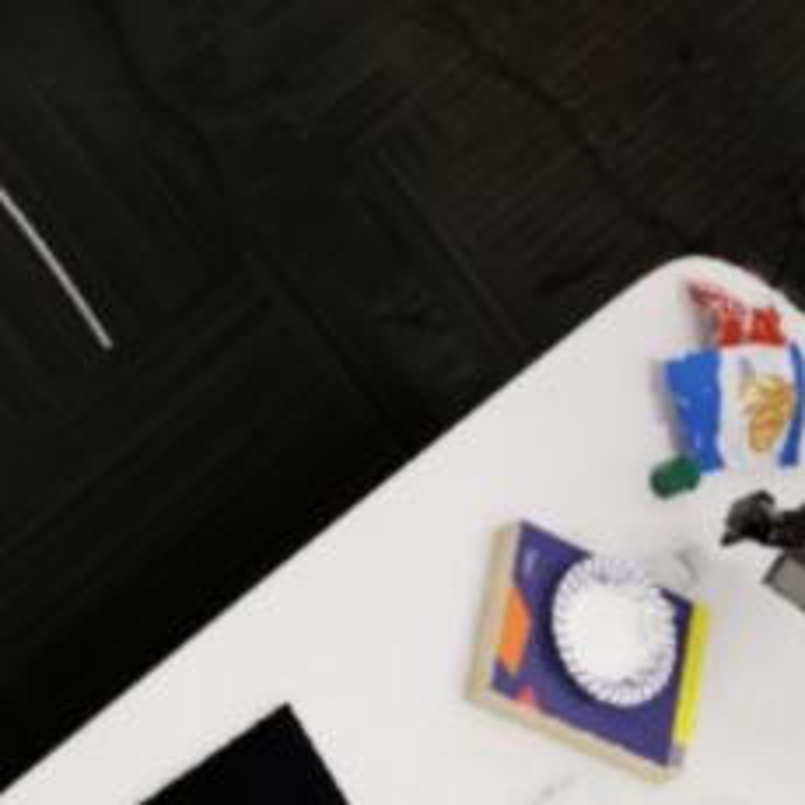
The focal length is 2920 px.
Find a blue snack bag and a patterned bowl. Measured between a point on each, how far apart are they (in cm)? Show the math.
Blue snack bag: pixel (757, 397), depth ≈ 308.7 cm
Patterned bowl: pixel (635, 656), depth ≈ 286.9 cm
Offset across the image ≈ 28.5 cm
Depth offset = 308.7 − 286.9 = 21.8 cm
Straight-line distance = √(offset across the image² + depth offset²) = √(28.5² + 21.8²) = 35.9 cm
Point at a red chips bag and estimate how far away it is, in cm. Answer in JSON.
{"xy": [733, 327], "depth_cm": 309.2}
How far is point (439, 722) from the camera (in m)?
2.77
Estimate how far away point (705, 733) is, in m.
2.97
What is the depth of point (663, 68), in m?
4.33
